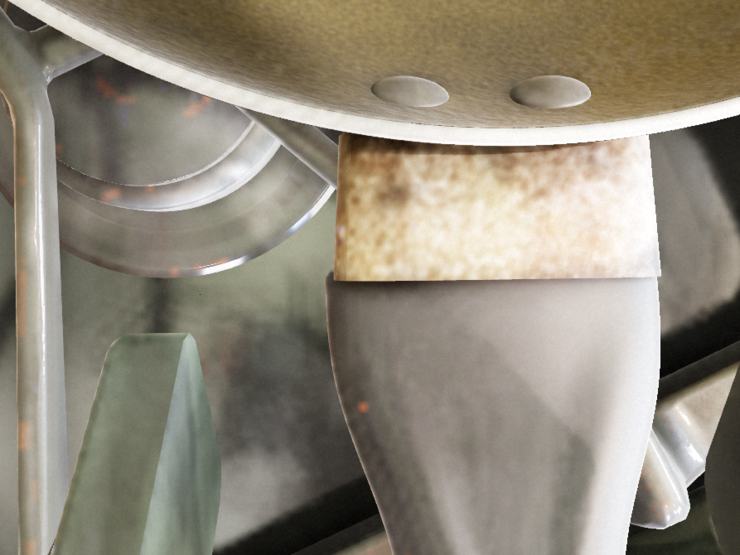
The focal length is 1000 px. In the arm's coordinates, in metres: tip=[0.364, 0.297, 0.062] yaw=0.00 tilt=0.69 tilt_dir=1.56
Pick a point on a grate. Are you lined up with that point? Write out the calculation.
Grate: pixel (38, 241)
Where the gripper would land, going straight down: (448, 355)
Error right in the picture: about -0.059 m
Error up in the picture: about 0.013 m
Picture right, in the arm's axes = (cos(yaw), sin(yaw)) = (cos(0.00), sin(0.00)) = (1.000, 0.000)
Picture up, in the arm's axes = (-sin(yaw), cos(yaw)) = (0.000, 1.000)
Move = error right * picture right + error up * picture up = -0.059 * (1.000, 0.000) + 0.013 * (0.000, 1.000) = (-0.059, 0.013) m
Goal = tip + move = (0.364, 0.297) + (-0.059, 0.013) = (0.305, 0.310) m
Distance to move = sqrt((-0.059)^2 + 0.013^2) = 0.060 m
Lined up (within 0.02 m)? 0.060 >= 0.02, so no
